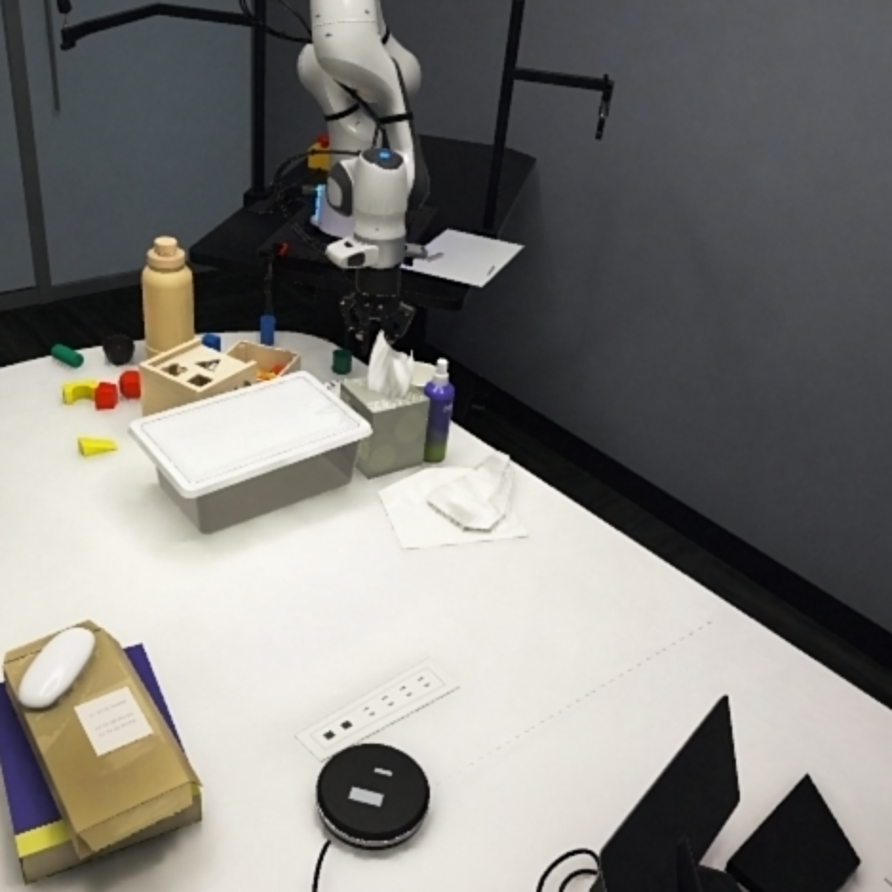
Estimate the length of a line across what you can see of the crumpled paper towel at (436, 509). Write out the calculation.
Actual span ≈ 20.7 cm
Opposite edges: (389, 519), (509, 494)
Span in the image = √((509 − 389)² + (519 − 494)²) = 123 px
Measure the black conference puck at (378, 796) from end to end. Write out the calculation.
Actual span ≈ 12.4 cm
Opposite edges: (316, 796), (429, 796)
Span in the image = 429 − 316 = 113 px
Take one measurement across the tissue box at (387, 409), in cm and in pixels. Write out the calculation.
Actual span ≈ 22.2 cm
Opposite edges: (373, 344), (401, 471)
Span in the image = √((401 − 373)² + (471 − 344)²) = 130 px
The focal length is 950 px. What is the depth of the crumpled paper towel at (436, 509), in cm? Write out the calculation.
Depth = focal length × actual span ÷ span in the image = 950 × 20.7 ÷ 123 = 159.9 cm
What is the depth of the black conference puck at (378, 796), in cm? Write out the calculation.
Depth = focal length × actual span ÷ span in the image = 950 × 12.4 ÷ 113 = 104.2 cm
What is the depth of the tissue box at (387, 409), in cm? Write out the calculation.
Depth = focal length × actual span ÷ span in the image = 950 × 22.2 ÷ 130 = 162.2 cm
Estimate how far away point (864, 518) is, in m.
2.333
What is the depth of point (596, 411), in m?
2.949
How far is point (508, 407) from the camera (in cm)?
326.1
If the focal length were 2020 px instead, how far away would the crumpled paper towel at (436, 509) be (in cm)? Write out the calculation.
Depth = focal length × actual span ÷ span in the image = 2020 × 20.7 ÷ 123 = 340.0 cm
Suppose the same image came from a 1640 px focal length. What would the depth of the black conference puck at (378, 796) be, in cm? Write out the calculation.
Depth = focal length × actual span ÷ span in the image = 1640 × 12.4 ÷ 113 = 180.0 cm
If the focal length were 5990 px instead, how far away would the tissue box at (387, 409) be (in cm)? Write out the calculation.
Depth = focal length × actual span ÷ span in the image = 5990 × 22.2 ÷ 130 = 1022.9 cm
